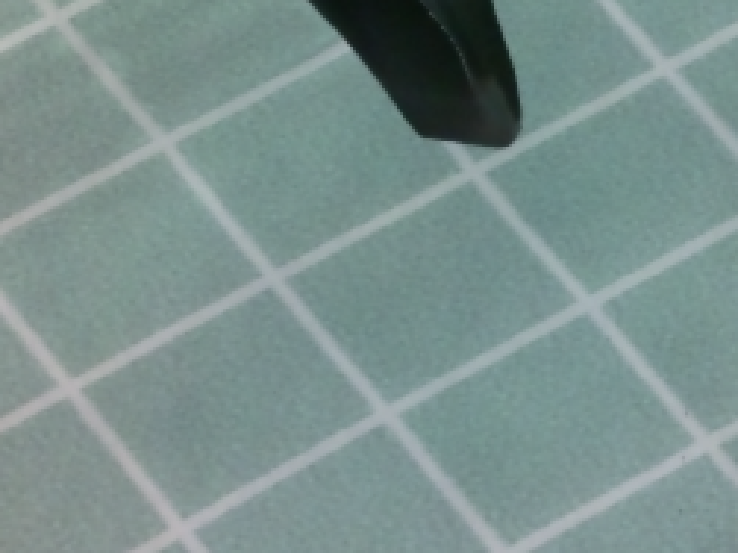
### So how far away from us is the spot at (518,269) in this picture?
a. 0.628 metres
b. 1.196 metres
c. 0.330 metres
b

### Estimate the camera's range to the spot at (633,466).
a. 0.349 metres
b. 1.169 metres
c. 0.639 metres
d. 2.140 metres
b

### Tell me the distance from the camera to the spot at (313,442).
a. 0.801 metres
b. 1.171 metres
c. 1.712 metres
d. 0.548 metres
b

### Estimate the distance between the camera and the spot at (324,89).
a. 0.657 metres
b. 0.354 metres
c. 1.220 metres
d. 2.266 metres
c

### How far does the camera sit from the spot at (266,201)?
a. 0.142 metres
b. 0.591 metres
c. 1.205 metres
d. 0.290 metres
c

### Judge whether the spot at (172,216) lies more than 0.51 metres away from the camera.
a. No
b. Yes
b

